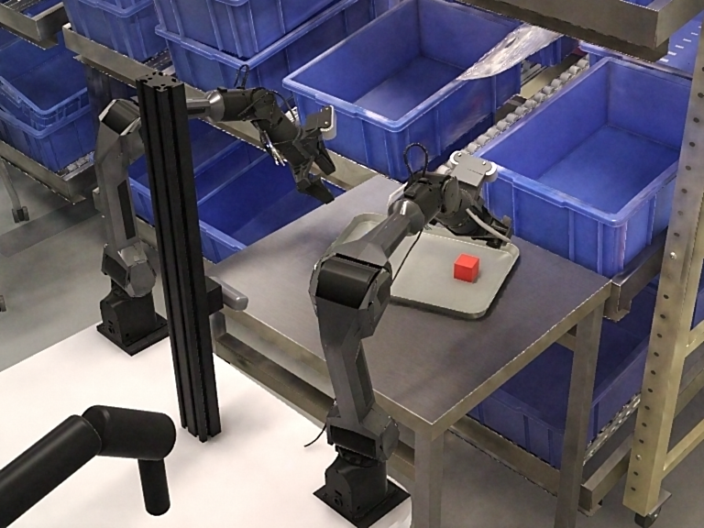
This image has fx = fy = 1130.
> Which lies at the greater depth: the red block at (466, 264) or the point at (346, 322)?
red block at (466, 264)
> How far is the point at (96, 33) from where the picture was taken, in metres? Just the number.
3.17
> Tell me the distance from the camera to the point at (63, 228). Use metres. Just the number.
3.82
> Which object, the point at (502, 399) or the point at (149, 223), has more distance to the camera?
point at (149, 223)
> Determine the distance from the point at (149, 223) to the red block at (466, 264). Use metres. Just the number.
1.52
